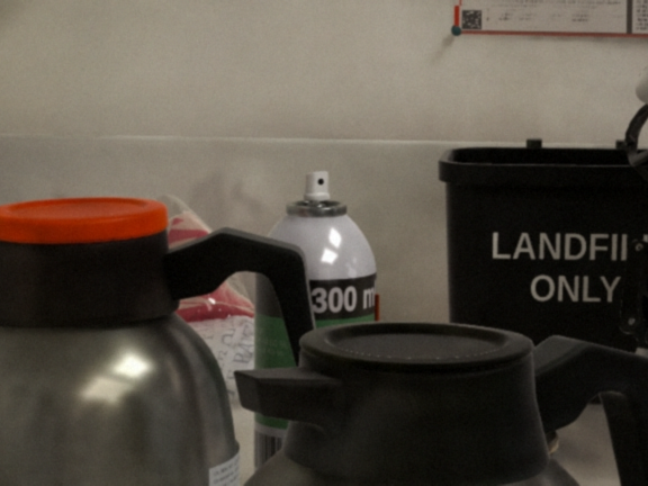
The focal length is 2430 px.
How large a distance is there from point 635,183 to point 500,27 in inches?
12.46

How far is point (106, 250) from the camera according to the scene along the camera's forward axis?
3.932 feet

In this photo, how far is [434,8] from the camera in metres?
1.894

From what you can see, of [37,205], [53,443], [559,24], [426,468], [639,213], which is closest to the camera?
[426,468]

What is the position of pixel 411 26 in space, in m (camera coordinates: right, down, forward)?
(0.068, -0.169, 1.898)

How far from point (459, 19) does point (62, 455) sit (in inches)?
31.67

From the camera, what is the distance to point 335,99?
75.24 inches

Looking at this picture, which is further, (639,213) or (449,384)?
(639,213)

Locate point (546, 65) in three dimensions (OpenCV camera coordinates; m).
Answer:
(0.173, -0.138, 1.893)

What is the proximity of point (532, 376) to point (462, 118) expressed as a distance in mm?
997

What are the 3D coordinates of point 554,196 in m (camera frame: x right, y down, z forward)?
(0.154, -0.031, 1.621)

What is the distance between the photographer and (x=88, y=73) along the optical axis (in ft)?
6.317

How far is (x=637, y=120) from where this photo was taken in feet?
5.290

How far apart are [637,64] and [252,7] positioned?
0.304 metres

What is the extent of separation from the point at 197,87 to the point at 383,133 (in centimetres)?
15.1

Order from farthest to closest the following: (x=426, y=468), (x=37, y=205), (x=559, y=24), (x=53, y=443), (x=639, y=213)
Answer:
(x=559, y=24) → (x=639, y=213) → (x=37, y=205) → (x=53, y=443) → (x=426, y=468)

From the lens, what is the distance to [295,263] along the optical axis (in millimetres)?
1223

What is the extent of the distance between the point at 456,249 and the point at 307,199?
357 millimetres

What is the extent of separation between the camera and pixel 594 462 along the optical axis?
58.42 inches

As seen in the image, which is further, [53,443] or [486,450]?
[53,443]

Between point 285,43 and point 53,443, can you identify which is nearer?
point 53,443

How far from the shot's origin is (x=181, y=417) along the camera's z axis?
1.199 metres

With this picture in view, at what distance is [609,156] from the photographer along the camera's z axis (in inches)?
68.08
